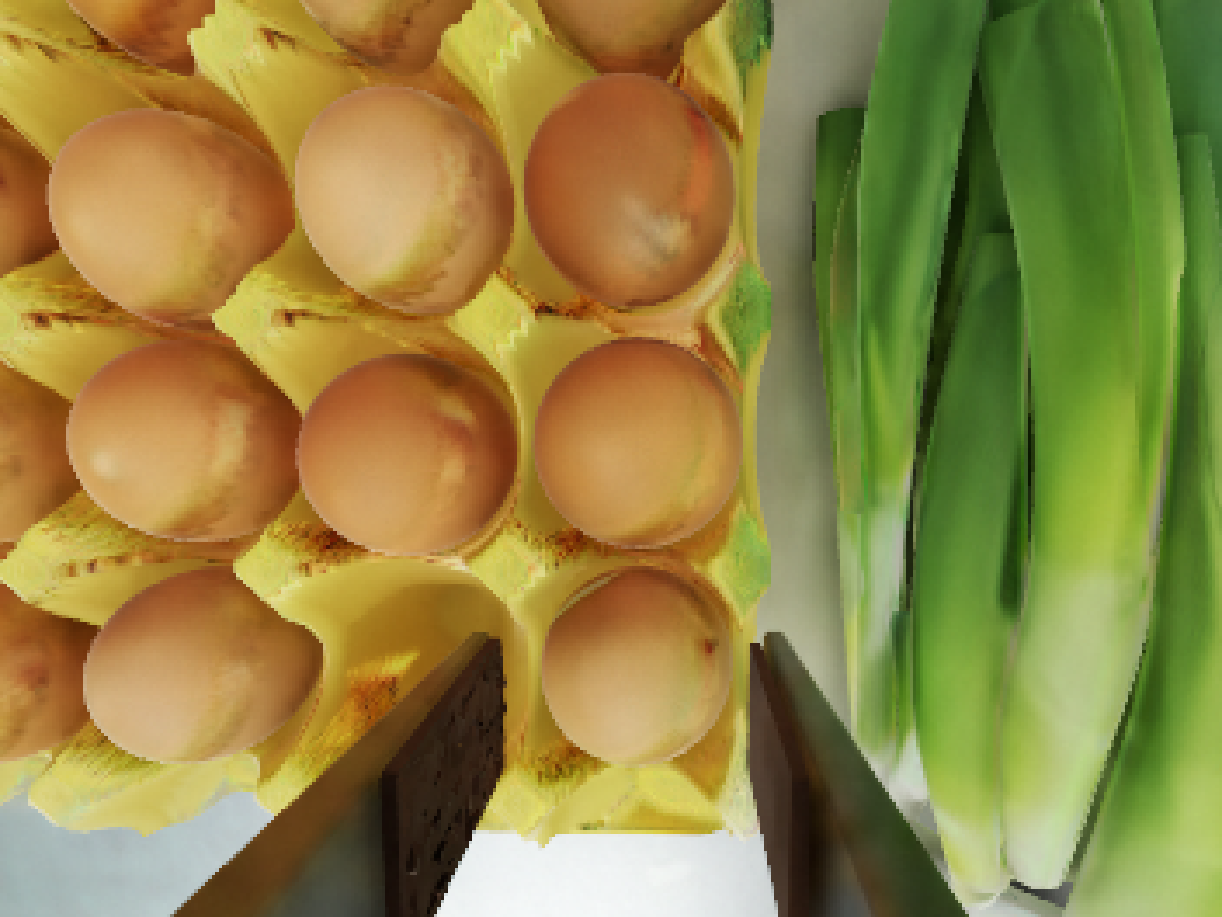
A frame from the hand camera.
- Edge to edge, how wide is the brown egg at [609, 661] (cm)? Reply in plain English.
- My estimate is 4.0 cm.
